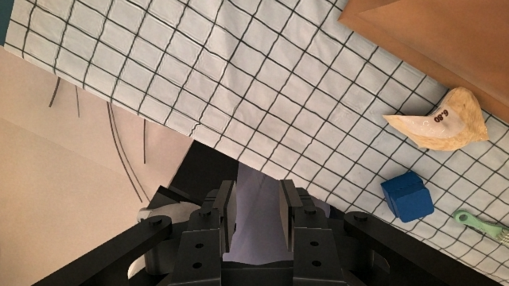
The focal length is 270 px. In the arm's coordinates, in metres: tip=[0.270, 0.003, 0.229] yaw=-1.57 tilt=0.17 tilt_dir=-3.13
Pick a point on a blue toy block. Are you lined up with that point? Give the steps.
Blue toy block: at (409, 196)
Spot straight below the gripper: (256, 86)
Gap right in the image: about 0.257 m
Gap up in the image: about -0.185 m
Image right, in the arm's axes = (cos(yaw), sin(yaw)) = (cos(-1.57), sin(-1.57)) = (0.001, -1.000)
Image up, in the arm's axes = (-sin(yaw), cos(yaw)) = (1.000, 0.001)
Move = gap right * image right + gap up * image up = 0.257 * (0.001, -1.000) + (-0.185) * (1.000, 0.001) = (-0.185, -0.257) m
Target = tip + move = (0.270, 0.003) + (-0.185, -0.257) = (0.085, -0.254) m
Distance to move = sqrt((-0.185)^2 + (-0.257)^2) = 0.317 m
Lined up (within 0.02 m)? 0.317 >= 0.02, so no
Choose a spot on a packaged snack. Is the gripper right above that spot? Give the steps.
Packaged snack: at (433, 130)
Spot straight below the gripper: (256, 86)
Gap right in the image: about 0.276 m
Gap up in the image: about -0.070 m
Image right, in the arm's axes = (cos(yaw), sin(yaw)) = (cos(-1.57), sin(-1.57)) = (0.001, -1.000)
Image up, in the arm's axes = (-sin(yaw), cos(yaw)) = (1.000, 0.001)
Move = gap right * image right + gap up * image up = 0.276 * (0.001, -1.000) + (-0.070) * (1.000, 0.001) = (-0.070, -0.276) m
Target = tip + move = (0.270, 0.003) + (-0.070, -0.276) = (0.200, -0.273) m
Distance to move = sqrt((-0.070)^2 + (-0.276)^2) = 0.285 m
Lined up (within 0.02 m)? 0.285 >= 0.02, so no
